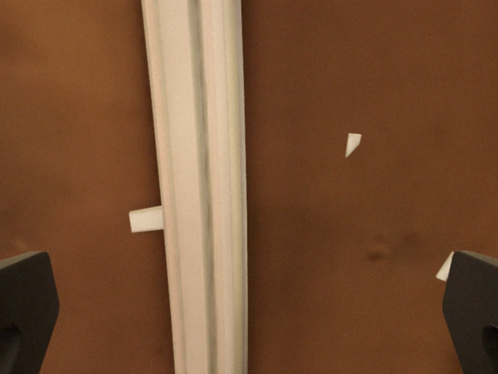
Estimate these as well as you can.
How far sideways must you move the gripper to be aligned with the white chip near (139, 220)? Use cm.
left: 3

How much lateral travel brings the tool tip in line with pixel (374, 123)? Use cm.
right: 4

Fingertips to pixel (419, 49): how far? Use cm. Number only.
8

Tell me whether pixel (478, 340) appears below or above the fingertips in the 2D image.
Below

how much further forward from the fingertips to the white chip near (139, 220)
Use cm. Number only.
5

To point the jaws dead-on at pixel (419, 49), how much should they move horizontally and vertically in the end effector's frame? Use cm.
right: 5 and up: 4

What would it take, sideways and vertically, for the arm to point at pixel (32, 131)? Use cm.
left: 6 and up: 2

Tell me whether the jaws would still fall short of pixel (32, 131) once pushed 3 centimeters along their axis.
Yes

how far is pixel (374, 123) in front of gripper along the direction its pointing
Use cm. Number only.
5

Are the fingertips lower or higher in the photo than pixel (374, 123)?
Lower

